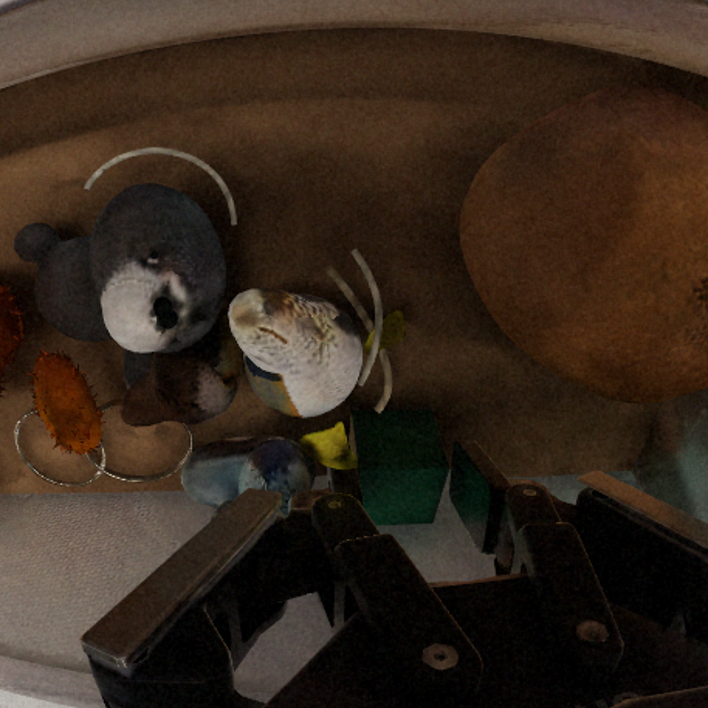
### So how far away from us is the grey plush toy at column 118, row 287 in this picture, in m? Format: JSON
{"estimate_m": 0.098}

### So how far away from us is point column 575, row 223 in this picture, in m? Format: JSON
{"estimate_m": 0.079}

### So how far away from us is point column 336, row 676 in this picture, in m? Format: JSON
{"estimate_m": 0.066}

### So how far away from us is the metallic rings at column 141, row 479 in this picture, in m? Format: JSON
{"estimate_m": 0.180}

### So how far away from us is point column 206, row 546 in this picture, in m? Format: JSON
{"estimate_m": 0.090}

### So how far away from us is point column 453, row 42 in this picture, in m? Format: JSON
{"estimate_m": 0.111}

